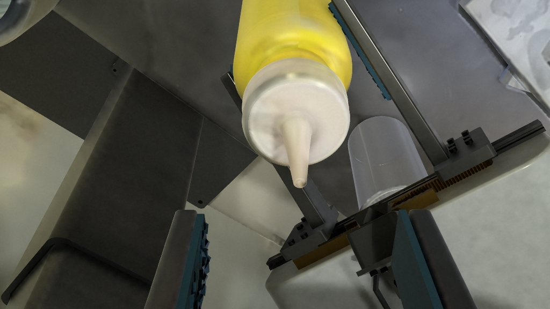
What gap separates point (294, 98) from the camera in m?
0.186

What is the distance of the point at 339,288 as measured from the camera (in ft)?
0.819

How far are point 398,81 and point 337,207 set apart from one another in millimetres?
343

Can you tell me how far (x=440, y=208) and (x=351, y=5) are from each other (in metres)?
0.101

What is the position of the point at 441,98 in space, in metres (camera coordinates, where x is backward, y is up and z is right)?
(-0.481, 0.053, 0.158)

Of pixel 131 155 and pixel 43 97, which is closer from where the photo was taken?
pixel 131 155

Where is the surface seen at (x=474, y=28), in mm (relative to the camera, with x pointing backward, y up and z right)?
(-439, 110, 174)

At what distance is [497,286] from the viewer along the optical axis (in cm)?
22.8

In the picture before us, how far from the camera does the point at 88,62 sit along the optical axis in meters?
1.027

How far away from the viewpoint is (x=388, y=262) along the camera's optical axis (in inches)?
7.96

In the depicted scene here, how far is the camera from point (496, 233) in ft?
0.731

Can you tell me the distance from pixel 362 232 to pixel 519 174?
7.2cm

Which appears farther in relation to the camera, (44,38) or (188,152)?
(44,38)

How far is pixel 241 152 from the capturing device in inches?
45.69

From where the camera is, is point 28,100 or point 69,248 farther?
point 28,100

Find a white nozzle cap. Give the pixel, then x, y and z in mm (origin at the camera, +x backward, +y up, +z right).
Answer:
(291, 110), at (-188, 16, 6)

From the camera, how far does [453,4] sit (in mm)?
427
